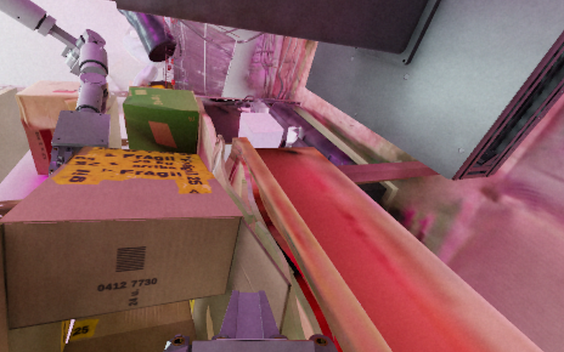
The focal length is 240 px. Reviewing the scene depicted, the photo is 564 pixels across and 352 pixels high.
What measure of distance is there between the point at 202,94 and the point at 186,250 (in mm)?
1395

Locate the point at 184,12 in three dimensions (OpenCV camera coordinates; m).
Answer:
(-0.154, -0.249, 0.317)

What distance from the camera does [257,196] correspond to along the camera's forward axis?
364mm

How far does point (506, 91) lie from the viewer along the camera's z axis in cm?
43.5

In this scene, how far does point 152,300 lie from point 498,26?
0.643 m

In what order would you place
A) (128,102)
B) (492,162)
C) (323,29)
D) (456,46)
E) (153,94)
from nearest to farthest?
1. (323,29)
2. (456,46)
3. (492,162)
4. (128,102)
5. (153,94)

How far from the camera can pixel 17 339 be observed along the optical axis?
0.205 m

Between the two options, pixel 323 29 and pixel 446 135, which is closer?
pixel 323 29

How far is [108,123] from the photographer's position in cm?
44.7

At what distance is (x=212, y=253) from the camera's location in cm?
26.6

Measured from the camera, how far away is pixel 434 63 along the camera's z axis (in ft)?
1.693

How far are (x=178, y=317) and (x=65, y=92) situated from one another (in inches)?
40.02

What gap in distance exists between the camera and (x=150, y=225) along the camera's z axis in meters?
0.218

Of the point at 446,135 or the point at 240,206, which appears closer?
the point at 240,206

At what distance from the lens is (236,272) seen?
0.284 metres

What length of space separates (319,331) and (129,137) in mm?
1133

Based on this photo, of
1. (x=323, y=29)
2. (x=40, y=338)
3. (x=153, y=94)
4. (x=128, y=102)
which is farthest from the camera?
(x=153, y=94)

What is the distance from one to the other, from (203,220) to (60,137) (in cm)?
37.7

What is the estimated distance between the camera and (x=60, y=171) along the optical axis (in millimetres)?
258

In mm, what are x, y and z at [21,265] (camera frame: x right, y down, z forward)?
(-220, 75, 174)

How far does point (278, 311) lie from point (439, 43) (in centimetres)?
56.8

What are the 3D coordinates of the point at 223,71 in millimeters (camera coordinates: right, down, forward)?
(-389, -655, 1368)
